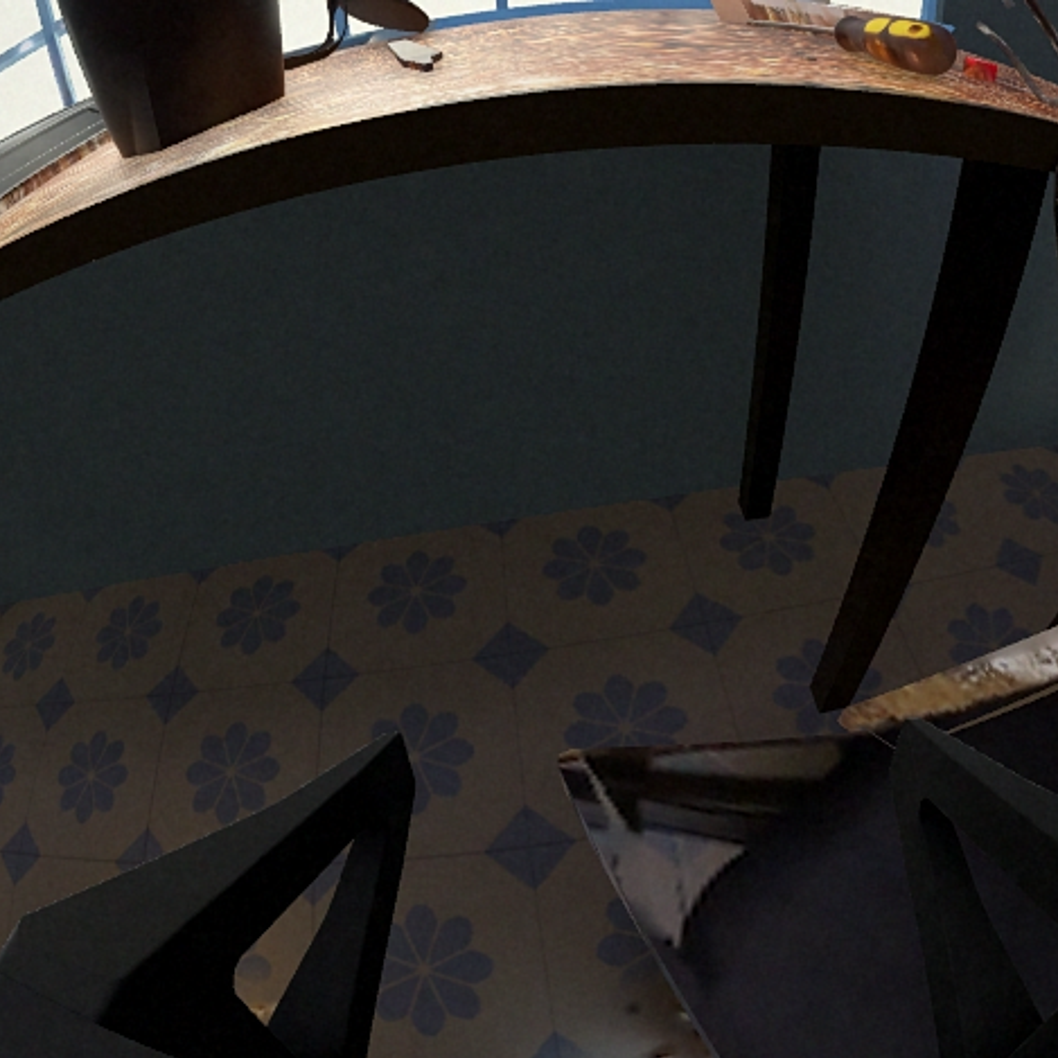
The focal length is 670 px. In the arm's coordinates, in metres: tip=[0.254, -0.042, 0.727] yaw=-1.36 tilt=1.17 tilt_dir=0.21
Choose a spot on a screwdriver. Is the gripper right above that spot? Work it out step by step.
Screwdriver: at (901, 39)
Going straight down, the gripper lands at: (646, 996)
Offset right in the picture ≈ 0.147 m
Offset up in the picture ≈ 0.338 m
Picture right, in the arm's axes = (cos(yaw), sin(yaw)) = (cos(-1.36), sin(-1.36)) = (0.209, -0.978)
Picture up, in the arm's axes = (-sin(yaw), cos(yaw)) = (0.978, 0.209)
Move = offset right · picture right + offset up · picture up = 0.147 · (0.209, -0.978) + 0.338 · (0.978, 0.209) = (0.361, -0.073) m
New position = tip + move = (0.254, -0.042) + (0.361, -0.073) = (0.615, -0.115) m
Length of the move = √(0.361² + (-0.073)²) = 0.368 m
Lined up (within 0.02 m)? 0.368 ≥ 0.02, so no
